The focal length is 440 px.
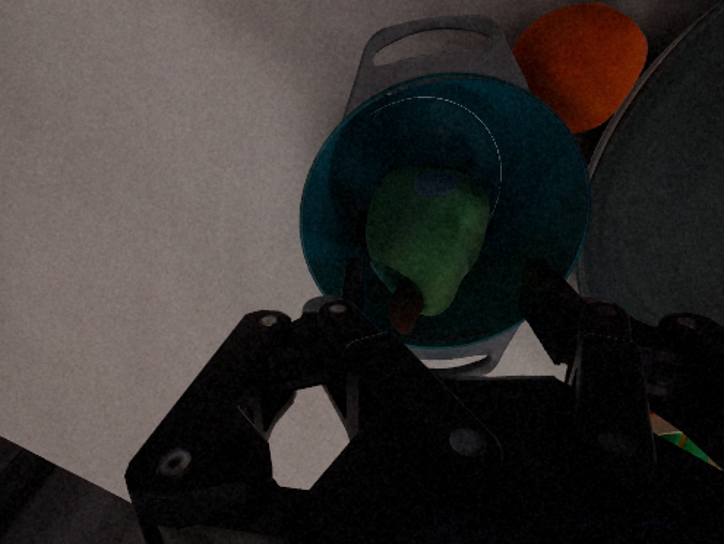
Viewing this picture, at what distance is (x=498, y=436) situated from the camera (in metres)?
0.083

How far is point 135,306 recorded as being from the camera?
0.934 ft

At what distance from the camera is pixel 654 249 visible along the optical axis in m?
0.253

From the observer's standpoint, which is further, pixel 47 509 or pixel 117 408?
pixel 47 509

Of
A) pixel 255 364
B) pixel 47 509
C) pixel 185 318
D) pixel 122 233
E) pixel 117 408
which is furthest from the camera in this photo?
pixel 47 509

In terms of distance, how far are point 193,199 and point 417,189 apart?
13.3cm

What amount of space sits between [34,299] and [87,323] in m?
0.035

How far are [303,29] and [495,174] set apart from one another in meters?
0.124

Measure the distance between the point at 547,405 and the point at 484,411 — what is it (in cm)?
1.4

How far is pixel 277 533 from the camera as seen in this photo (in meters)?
0.072

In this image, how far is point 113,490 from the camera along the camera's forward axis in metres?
0.362

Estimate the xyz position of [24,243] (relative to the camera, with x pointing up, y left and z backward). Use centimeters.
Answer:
(1.7, 20.7, -26.7)

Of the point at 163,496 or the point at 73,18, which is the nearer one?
the point at 163,496

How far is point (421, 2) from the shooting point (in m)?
0.210

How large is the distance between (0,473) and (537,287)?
39.73 inches

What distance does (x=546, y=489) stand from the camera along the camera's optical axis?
73mm

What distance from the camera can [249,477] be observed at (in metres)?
0.073

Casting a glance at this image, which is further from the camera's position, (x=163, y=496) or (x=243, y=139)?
(x=243, y=139)

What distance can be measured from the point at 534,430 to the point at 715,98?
227 mm

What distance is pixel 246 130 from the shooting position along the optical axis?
0.236 meters

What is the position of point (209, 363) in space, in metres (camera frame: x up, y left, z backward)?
(-0.021, 0.035, -0.099)

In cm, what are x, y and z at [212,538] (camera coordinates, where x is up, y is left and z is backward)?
(-4.6, 2.6, -7.5)

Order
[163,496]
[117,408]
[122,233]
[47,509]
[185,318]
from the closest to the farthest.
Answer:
[163,496] < [122,233] < [185,318] < [117,408] < [47,509]
